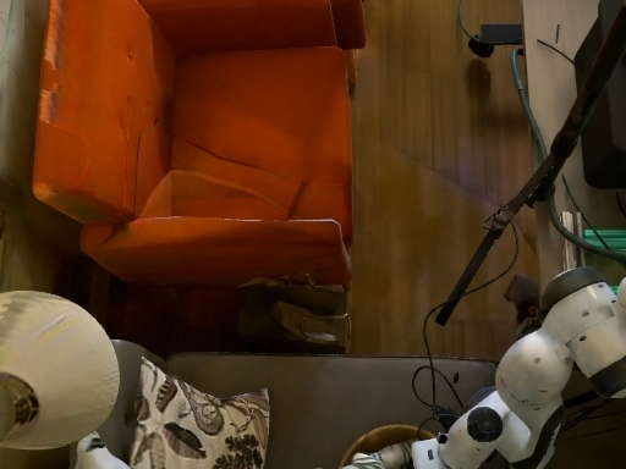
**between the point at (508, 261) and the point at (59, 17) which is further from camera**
the point at (508, 261)

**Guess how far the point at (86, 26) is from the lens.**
184 cm

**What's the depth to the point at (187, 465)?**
176 cm

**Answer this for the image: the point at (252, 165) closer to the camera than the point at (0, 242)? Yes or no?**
no

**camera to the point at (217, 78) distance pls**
225 cm

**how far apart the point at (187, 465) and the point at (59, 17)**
101 cm

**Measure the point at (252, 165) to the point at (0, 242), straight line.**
65 cm

